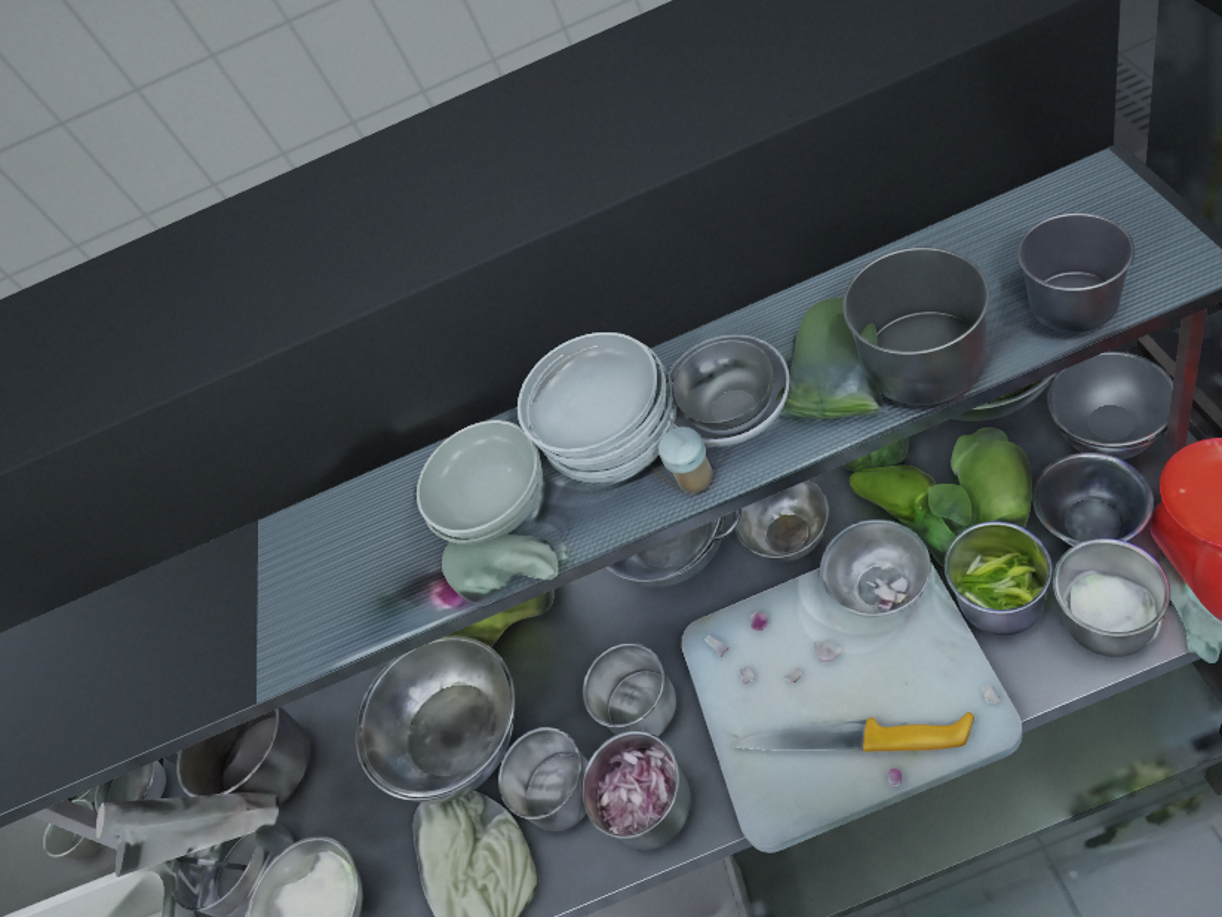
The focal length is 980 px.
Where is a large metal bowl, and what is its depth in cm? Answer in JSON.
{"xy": [445, 684], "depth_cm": 155.2}
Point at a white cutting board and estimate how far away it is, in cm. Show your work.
Position in the image: (920, 653)
Endpoints: (713, 745), (974, 636)
Span in pixels = √((974 - 713)² + (745 - 636)²) = 283 px
True span ≈ 39.5 cm
Depth = focal length · true span / span in pixels = 980 · 39.5 / 283 = 136.8 cm
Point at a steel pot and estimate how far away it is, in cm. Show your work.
Position in the image: (1077, 278)
Endpoints: (1075, 212), (1075, 332)
Span in pixels = 332 - 212 = 120 px
True span ≈ 14.2 cm
Depth = focal length · true span / span in pixels = 980 · 14.2 / 120 = 116.0 cm
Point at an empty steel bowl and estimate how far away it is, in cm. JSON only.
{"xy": [1118, 511], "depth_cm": 144.3}
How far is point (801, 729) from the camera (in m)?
1.34
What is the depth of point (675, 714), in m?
1.45
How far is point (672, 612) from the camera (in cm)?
156.3
